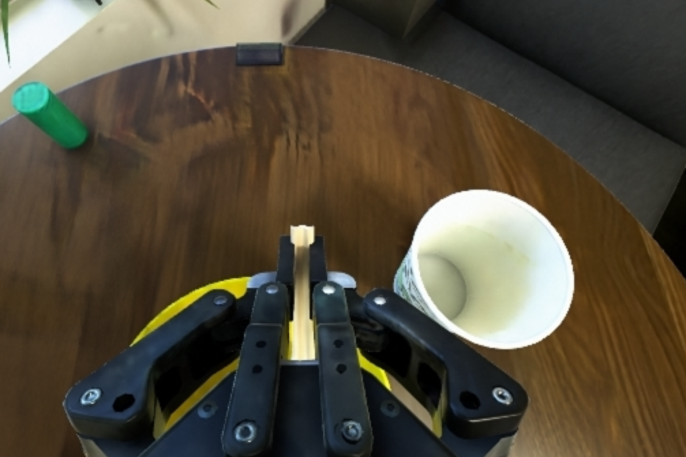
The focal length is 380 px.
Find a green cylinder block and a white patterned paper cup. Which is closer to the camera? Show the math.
Green cylinder block: pixel (51, 116), depth ≈ 31.6 cm
White patterned paper cup: pixel (505, 247), depth ≈ 25.8 cm
Depths: 25.8 < 31.6
Answer: white patterned paper cup
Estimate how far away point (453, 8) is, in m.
1.239
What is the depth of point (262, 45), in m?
0.401
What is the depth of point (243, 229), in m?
0.335
